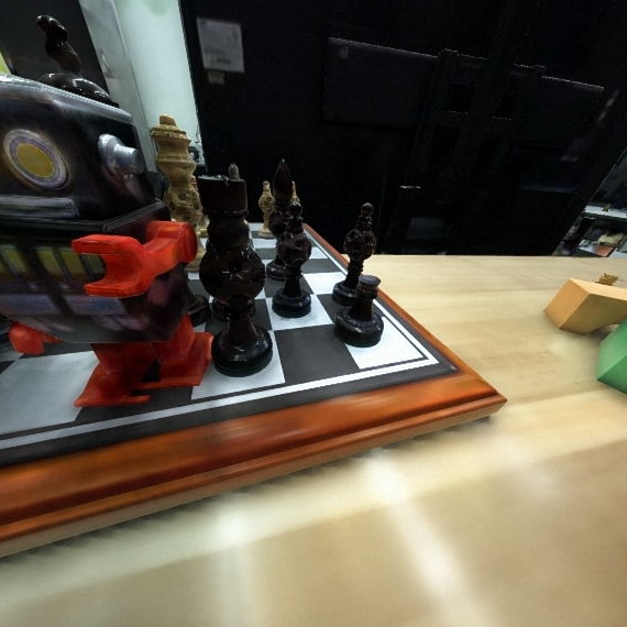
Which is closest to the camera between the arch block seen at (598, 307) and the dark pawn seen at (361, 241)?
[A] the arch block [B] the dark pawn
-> B
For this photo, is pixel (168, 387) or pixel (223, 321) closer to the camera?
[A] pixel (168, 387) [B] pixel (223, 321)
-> A
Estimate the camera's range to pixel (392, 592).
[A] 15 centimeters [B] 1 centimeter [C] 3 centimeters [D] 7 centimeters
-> D
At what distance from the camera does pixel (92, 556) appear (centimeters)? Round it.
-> 6 centimeters
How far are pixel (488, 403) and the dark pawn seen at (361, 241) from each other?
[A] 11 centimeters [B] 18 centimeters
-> A
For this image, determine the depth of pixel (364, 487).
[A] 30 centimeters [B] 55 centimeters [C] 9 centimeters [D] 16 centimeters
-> C
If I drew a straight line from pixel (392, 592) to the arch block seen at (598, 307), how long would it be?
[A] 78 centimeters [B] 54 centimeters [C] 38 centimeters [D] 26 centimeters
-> D
